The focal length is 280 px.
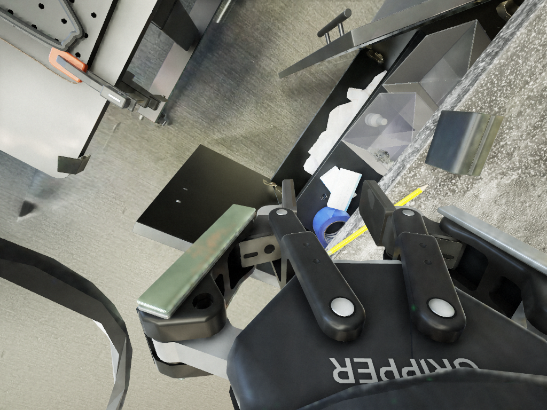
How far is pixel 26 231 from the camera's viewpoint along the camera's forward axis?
1.21m

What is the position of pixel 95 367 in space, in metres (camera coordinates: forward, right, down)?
(1.529, -0.976, 0.891)

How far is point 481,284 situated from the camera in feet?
0.35

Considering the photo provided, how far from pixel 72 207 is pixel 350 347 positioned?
1.43 m

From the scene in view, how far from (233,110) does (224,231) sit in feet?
3.63

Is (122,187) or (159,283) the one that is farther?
(122,187)

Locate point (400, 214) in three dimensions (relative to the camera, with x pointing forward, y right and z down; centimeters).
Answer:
(12.0, 5.5, 0.4)

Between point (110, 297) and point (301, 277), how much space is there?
1593mm

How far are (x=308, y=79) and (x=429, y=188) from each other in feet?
2.85

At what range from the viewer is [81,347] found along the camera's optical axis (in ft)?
4.82

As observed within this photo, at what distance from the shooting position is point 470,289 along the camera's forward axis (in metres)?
0.11

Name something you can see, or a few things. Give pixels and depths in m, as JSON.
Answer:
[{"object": "yellow pencil", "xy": [331, 250], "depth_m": 0.410}]

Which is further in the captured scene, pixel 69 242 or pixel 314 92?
pixel 69 242

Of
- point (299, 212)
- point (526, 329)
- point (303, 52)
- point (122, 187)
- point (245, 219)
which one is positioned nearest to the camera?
point (526, 329)

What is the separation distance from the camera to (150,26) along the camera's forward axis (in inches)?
39.16

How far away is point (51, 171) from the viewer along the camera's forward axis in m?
0.40

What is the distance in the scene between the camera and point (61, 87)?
1.200 ft

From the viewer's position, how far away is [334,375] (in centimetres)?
6.3
